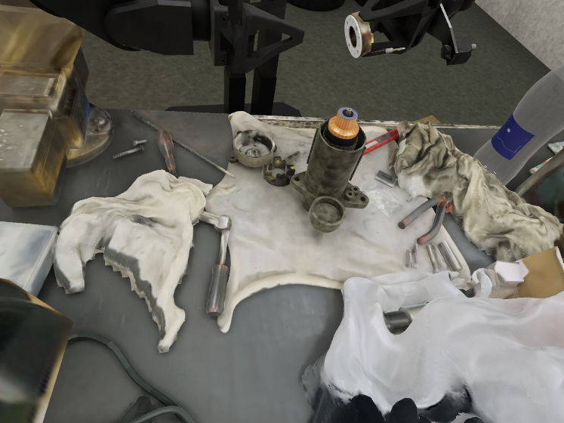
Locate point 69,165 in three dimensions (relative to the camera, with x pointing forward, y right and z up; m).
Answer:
(0.511, -0.313, 0.069)

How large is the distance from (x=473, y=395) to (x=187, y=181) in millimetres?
432

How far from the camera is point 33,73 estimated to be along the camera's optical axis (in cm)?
46.8

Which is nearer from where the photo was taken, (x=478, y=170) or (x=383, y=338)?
(x=383, y=338)

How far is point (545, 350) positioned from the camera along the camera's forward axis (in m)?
0.28

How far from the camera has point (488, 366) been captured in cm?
30.3

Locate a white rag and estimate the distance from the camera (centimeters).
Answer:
(148, 211), 44.9 centimeters

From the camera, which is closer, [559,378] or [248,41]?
[559,378]

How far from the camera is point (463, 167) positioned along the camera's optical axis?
1.844ft

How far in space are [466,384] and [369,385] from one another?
92 mm

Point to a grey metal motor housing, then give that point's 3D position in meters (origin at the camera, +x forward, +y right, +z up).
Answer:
(322,190), at (0.468, 0.057, 0.029)

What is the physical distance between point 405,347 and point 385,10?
406 millimetres

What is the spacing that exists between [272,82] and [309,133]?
1.545ft

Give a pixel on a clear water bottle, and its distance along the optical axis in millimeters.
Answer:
(525, 129), 517 millimeters

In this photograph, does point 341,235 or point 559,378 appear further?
point 341,235

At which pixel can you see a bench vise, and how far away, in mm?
[35, 155], 415 mm

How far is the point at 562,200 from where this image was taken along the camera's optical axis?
1.745 ft

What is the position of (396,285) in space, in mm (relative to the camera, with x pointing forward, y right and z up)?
(464, 162, -105)

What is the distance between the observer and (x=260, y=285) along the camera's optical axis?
44.2cm

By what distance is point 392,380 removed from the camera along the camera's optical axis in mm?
374

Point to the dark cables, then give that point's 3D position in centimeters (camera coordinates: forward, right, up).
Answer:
[151, 388], at (35.5, -13.6, -18.5)

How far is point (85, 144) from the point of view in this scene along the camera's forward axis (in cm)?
53.1
